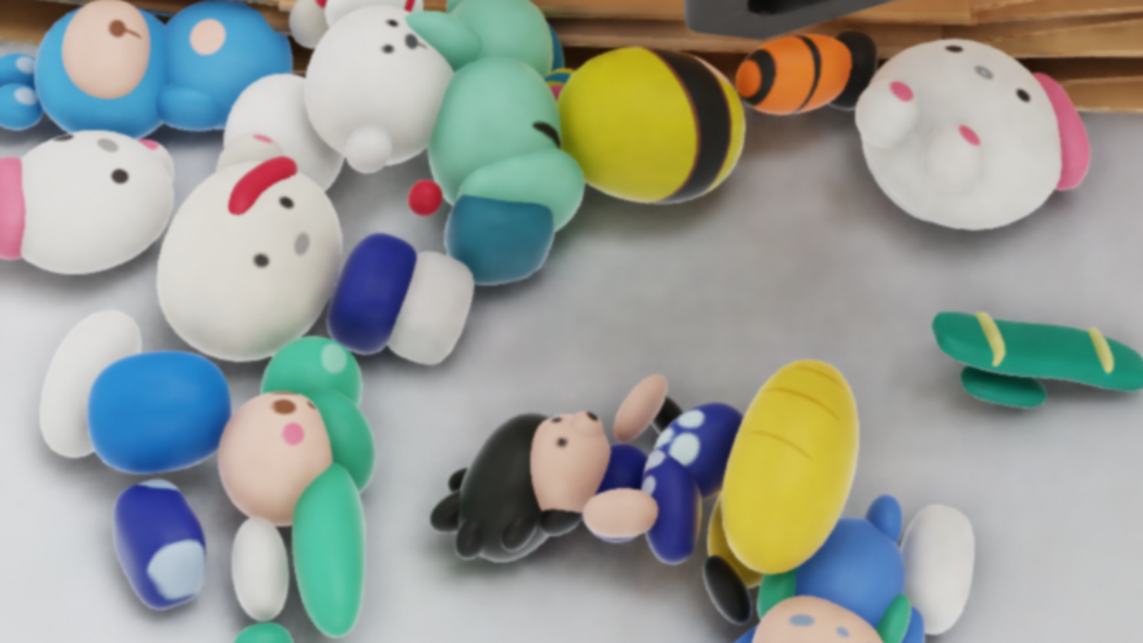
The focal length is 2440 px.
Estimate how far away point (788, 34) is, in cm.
53.5
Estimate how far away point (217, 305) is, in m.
0.472
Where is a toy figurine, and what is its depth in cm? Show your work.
Pixel: (514, 499)
Opposite edges: (499, 425), (844, 508)
Size in the image = √((844 − 499)² + (508 − 425)²) = 355 px
True size ≈ 6.7 cm
Depth = focal length × true size ÷ size in the image = 2440 × 6.7 ÷ 355 = 46.1 cm
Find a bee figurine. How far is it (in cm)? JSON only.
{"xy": [676, 110], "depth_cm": 49.8}
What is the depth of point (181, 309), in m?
0.474
